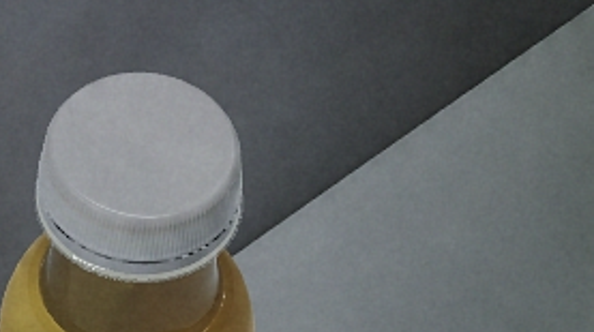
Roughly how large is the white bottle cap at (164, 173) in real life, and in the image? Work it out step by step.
Real span ≈ 3.9 cm
Edge pixels: (39, 173), (241, 173)
Apparent span = 241 - 39 = 202 px
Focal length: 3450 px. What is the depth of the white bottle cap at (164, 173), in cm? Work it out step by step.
Distance from the camera = focal length × real span / apparent span = 3450 × 3.9 / 202 = 66.6 cm
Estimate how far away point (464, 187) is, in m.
0.90
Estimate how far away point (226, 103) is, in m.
0.82
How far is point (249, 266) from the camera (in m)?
0.88
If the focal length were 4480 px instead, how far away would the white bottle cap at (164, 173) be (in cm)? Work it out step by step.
Distance from the camera = focal length × real span / apparent span = 4480 × 3.9 / 202 = 86.5 cm
